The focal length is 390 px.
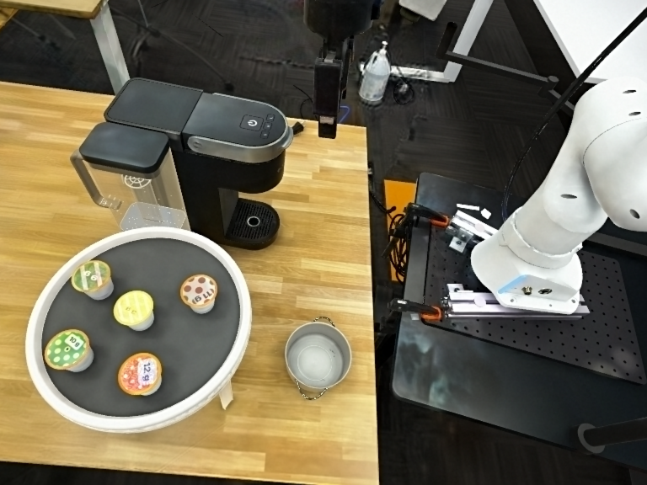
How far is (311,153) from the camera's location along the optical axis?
1057 millimetres

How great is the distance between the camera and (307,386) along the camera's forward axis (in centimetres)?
66.2

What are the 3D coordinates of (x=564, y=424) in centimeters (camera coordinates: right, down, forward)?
(44.8, 34.0, 74.3)

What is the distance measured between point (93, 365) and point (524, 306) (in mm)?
759

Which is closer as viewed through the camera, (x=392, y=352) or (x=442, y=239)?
(x=442, y=239)

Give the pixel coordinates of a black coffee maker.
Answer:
(219, 130)

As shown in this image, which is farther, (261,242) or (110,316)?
(261,242)

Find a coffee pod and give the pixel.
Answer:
(144, 372)

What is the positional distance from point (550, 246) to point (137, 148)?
27.27 inches

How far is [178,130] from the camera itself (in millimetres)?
605

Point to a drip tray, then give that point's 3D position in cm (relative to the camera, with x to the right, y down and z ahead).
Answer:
(255, 221), at (-16.2, -4.9, 90.0)

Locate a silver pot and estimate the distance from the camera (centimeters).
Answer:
[318,347], 75.8 centimeters

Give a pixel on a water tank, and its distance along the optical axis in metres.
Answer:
[164, 205], 0.637 metres

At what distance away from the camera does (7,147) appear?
0.919 m

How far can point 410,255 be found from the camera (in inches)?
35.57

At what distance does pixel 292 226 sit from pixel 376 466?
0.515 meters

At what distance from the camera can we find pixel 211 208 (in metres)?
0.749

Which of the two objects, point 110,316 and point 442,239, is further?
point 442,239

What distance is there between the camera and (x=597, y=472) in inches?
56.01

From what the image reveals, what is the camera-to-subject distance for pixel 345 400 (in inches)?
28.10

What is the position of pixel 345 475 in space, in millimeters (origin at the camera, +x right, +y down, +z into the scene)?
(36, 390, 647)

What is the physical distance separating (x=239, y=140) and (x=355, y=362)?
1.533ft
